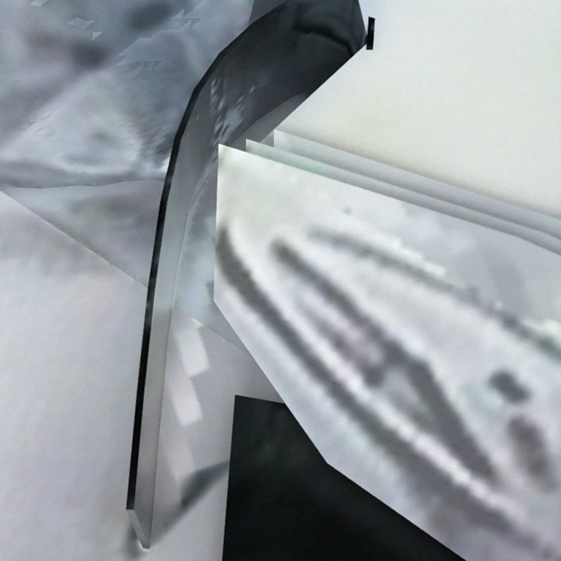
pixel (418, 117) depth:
0.369 m.
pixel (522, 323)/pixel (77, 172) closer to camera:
Pixel (522, 323).
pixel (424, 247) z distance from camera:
0.342 m.
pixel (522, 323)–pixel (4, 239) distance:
0.169 m.
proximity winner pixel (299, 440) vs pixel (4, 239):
Pixel (299, 440).
